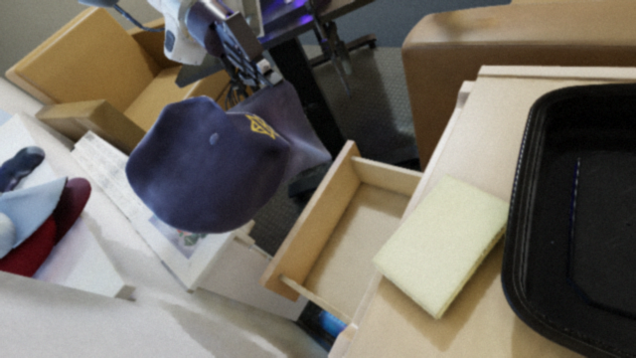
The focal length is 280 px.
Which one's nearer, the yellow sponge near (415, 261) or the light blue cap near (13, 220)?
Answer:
the yellow sponge
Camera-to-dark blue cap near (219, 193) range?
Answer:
roughly 304 mm
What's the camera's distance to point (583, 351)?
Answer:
roughly 157 mm
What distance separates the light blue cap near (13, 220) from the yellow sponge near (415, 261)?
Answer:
roughly 566 mm
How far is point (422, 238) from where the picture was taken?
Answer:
roughly 246 mm
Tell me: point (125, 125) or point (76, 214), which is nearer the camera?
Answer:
point (76, 214)
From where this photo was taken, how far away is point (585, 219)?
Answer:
roughly 224 mm
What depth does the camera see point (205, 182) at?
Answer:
roughly 311 mm
